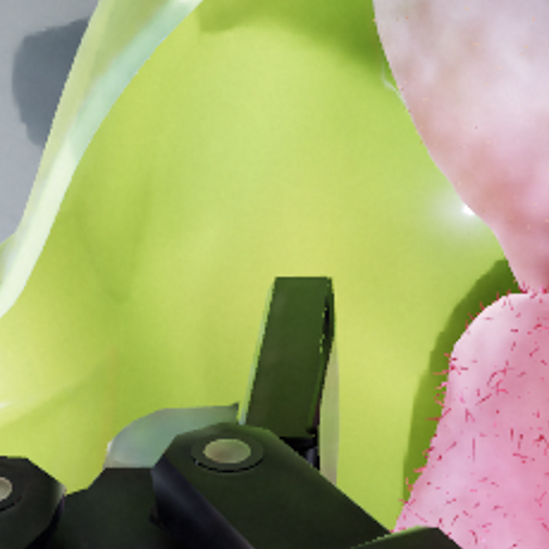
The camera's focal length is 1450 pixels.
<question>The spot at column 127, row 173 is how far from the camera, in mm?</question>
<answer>Roughly 225 millimeters from the viewpoint.</answer>
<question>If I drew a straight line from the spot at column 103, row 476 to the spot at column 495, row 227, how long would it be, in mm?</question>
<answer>My estimate is 87 millimeters.</answer>
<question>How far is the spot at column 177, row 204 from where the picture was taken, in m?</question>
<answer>It's roughly 0.241 meters from the lens.</answer>
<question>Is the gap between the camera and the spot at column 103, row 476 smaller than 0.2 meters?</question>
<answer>Yes.</answer>
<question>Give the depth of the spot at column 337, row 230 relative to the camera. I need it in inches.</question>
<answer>The spot at column 337, row 230 sits about 10.6 inches away.</answer>
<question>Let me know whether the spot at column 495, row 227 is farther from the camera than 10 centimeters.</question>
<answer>Yes.</answer>
